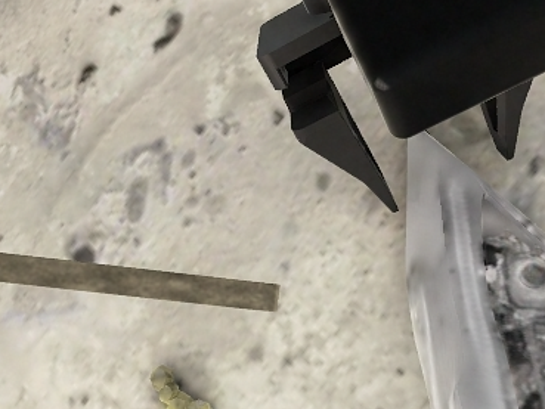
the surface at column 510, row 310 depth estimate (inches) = 6.2
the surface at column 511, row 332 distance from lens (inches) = 5.9
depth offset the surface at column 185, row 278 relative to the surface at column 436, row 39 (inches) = 4.4
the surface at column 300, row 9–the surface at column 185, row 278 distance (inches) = 4.9
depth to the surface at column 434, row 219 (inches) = 7.7
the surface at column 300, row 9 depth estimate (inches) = 7.9
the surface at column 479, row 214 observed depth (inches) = 7.2
